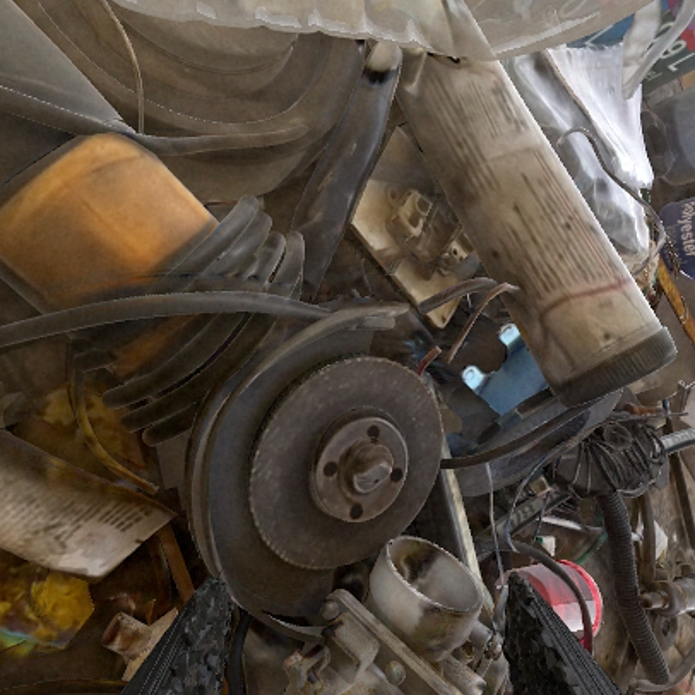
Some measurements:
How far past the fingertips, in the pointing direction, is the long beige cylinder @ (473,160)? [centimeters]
About 17.9 cm.

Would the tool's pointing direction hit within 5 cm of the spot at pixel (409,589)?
No.

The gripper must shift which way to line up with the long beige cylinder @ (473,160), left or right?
Right.

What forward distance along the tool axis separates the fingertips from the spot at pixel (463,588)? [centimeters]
About 5.8 cm.

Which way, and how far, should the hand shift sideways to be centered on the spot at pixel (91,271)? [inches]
3.2 in left.

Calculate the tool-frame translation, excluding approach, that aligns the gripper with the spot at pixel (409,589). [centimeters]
1.8 cm right, 6.3 cm down.

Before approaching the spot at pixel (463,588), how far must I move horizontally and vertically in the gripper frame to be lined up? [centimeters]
4.4 cm right, 8.7 cm down.

